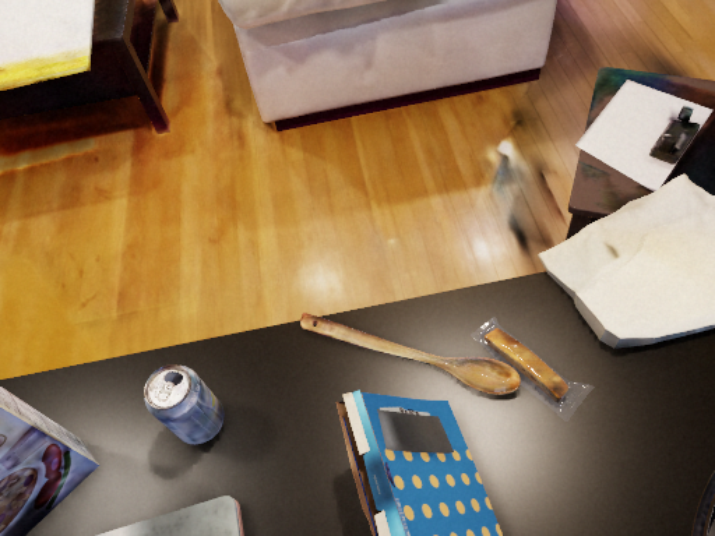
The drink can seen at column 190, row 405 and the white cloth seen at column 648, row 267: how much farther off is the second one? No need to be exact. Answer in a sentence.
The white cloth seen at column 648, row 267 is farther by 5 inches.

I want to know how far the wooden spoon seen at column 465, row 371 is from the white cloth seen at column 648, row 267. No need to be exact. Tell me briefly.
Close to 11 inches.

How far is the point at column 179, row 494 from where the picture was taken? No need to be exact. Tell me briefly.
Around 28 inches.

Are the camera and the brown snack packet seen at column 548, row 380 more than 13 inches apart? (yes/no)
Yes.

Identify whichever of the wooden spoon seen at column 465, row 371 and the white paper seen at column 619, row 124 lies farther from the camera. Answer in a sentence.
That's the white paper.

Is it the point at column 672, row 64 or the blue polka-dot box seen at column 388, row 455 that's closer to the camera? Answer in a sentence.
The blue polka-dot box seen at column 388, row 455 sits closer.

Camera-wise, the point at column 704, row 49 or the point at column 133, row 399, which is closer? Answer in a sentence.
The point at column 133, row 399 is closer.

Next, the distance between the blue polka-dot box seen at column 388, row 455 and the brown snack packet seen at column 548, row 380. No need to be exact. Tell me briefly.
Approximately 10 inches.

